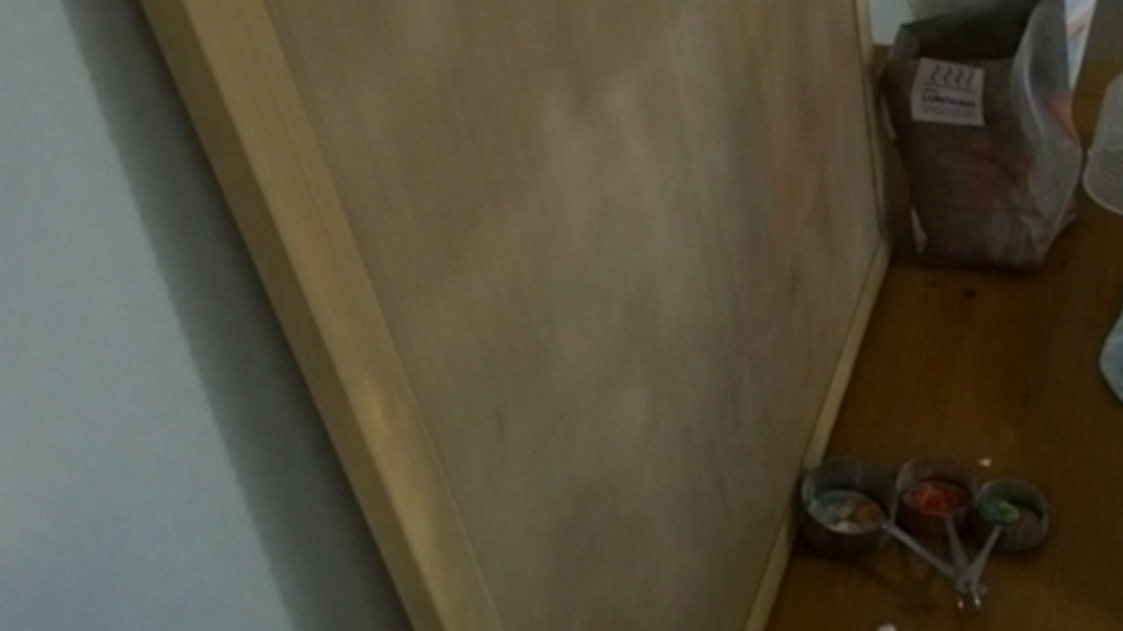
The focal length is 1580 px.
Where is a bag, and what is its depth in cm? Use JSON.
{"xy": [973, 172], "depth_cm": 157.6}
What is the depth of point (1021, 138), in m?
1.528
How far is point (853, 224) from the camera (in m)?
1.541
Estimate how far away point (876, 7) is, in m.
2.097
